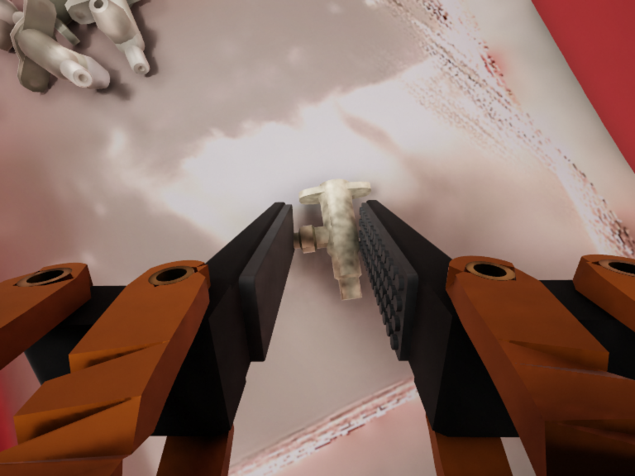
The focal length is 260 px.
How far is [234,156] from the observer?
0.469ft

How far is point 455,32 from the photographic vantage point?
0.148 metres

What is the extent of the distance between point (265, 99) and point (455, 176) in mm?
111

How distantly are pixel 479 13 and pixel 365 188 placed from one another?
0.434ft

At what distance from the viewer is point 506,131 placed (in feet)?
0.458

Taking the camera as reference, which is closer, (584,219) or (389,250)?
(389,250)

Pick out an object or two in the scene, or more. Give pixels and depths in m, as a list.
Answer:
- valve fitting (347, 271): 0.103 m
- pipe fitting (38, 62): 0.131 m

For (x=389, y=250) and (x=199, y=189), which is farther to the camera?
(x=199, y=189)

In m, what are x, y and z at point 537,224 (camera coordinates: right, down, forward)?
(0.111, -0.007, 0.132)

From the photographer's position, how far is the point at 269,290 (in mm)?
62

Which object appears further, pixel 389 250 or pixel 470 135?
pixel 470 135

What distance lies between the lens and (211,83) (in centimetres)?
14.9

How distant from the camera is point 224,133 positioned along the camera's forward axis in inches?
5.71

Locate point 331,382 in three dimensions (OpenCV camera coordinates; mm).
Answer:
(7, 69, 126)

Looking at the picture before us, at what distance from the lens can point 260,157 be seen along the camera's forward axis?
142 mm

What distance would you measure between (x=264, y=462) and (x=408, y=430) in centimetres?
6.8

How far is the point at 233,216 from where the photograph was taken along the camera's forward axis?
139mm

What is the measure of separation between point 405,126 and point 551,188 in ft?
0.263
